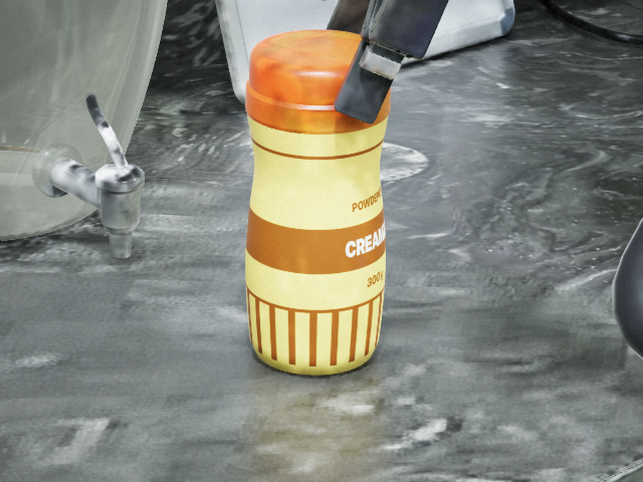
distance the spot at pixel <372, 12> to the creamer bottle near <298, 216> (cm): 12
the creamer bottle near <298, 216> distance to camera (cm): 110
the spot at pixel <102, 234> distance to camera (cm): 130
